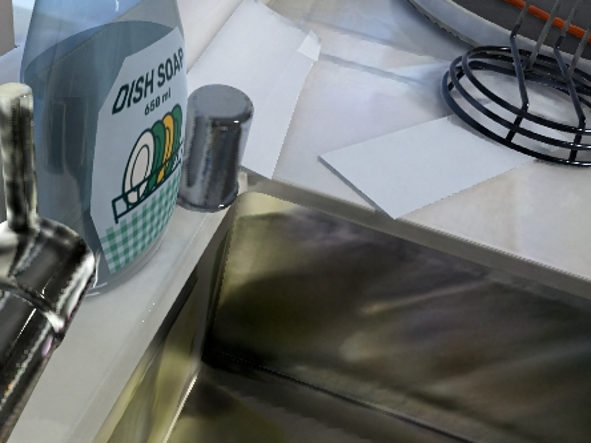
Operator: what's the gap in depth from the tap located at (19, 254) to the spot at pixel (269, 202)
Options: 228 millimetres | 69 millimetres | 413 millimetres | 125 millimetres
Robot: 228 millimetres
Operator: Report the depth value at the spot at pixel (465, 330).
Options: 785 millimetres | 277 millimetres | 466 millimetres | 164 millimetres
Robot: 466 millimetres
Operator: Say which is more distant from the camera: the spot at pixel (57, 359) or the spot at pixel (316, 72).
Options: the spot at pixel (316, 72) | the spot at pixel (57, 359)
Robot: the spot at pixel (316, 72)
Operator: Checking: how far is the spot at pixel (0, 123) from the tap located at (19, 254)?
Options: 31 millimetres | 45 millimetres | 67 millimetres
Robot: 45 millimetres
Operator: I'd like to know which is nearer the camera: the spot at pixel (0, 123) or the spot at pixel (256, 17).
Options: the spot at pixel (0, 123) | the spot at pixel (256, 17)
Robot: the spot at pixel (0, 123)
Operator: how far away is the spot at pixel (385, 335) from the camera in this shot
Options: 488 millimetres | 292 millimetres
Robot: 488 millimetres
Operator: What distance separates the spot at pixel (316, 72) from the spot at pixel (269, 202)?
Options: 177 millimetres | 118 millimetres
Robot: 177 millimetres
